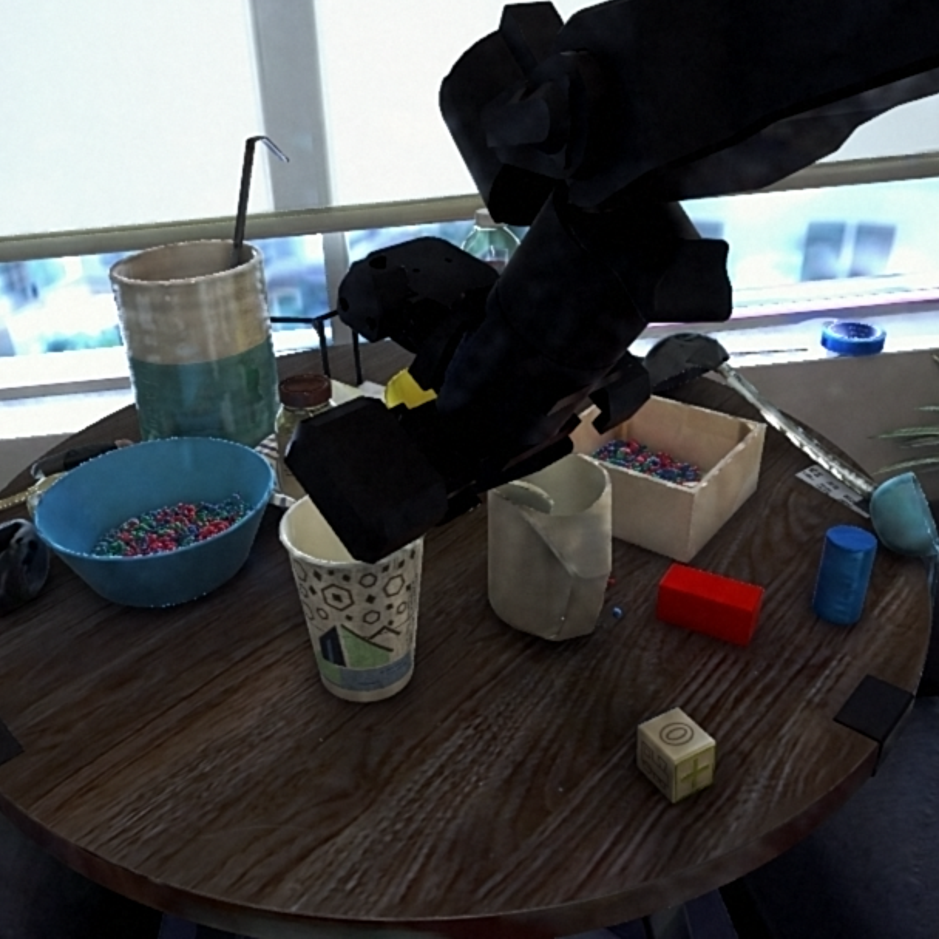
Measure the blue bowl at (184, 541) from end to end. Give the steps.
True size ≈ 16.4 cm
Edge pixels: (34, 522), (259, 522)
Size in the image = 259 − 34 = 225 px
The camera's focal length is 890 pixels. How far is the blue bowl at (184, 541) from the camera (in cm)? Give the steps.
Distance from the camera = focal length × true size ÷ size in the image = 890 × 16.4 ÷ 225 = 64.9 cm
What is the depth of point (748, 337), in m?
1.538
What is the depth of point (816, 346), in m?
1.484
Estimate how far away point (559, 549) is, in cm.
53.4
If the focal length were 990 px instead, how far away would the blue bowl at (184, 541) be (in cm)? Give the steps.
Distance from the camera = focal length × true size ÷ size in the image = 990 × 16.4 ÷ 225 = 72.2 cm
